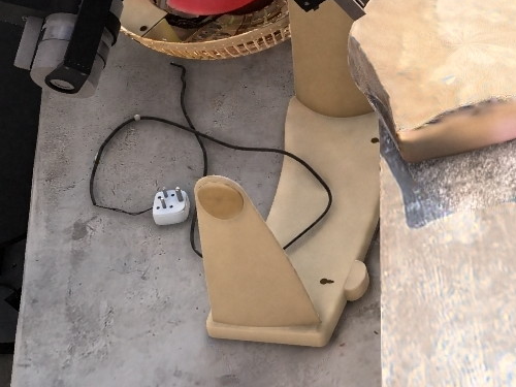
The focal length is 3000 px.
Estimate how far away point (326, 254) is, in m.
3.807
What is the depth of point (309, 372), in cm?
369.9
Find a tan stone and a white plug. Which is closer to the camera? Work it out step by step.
Tan stone: pixel (489, 61), depth ~ 340.1 cm
White plug: pixel (164, 208), depth ~ 391.8 cm
Depths: 340.1 < 391.8
Closer: tan stone
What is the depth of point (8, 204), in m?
4.110
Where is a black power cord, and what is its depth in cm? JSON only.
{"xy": [204, 156], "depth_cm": 400.1}
